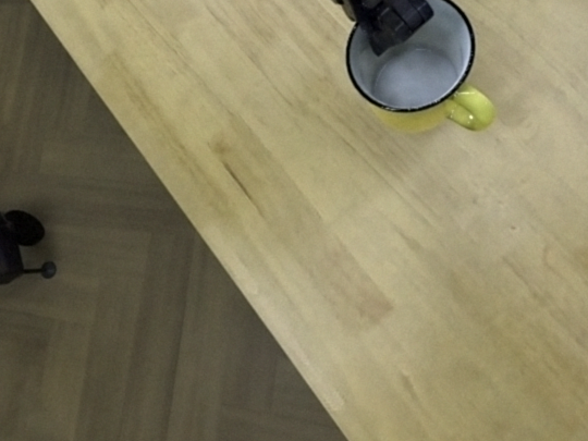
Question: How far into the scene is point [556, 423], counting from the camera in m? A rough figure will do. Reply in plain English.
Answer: Looks like 0.39 m.

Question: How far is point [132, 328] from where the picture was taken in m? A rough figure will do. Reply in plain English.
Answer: Maybe 1.32 m.

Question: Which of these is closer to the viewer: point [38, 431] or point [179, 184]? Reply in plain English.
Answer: Point [179, 184], I think.

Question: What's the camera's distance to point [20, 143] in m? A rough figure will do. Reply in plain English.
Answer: Depth: 1.48 m.

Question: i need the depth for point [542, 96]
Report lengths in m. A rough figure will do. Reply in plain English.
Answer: Approximately 0.40 m.

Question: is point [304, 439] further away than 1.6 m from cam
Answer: no

